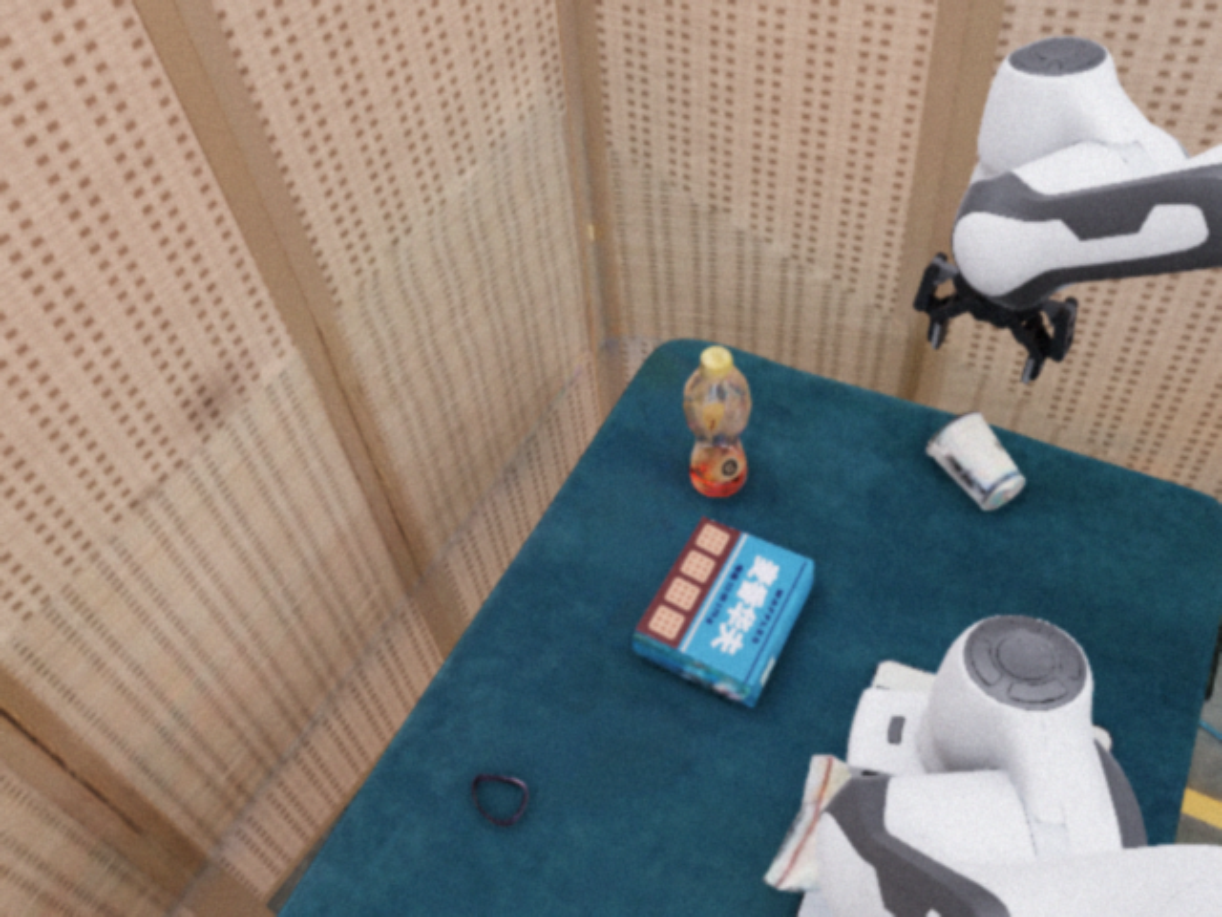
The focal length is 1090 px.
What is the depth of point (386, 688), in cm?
172.0
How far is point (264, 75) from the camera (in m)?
1.055
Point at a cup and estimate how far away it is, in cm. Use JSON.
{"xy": [955, 447], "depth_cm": 121.0}
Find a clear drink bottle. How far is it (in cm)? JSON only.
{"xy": [705, 404], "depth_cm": 114.7}
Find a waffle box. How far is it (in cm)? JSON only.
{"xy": [736, 644], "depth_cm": 109.5}
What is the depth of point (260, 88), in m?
1.059
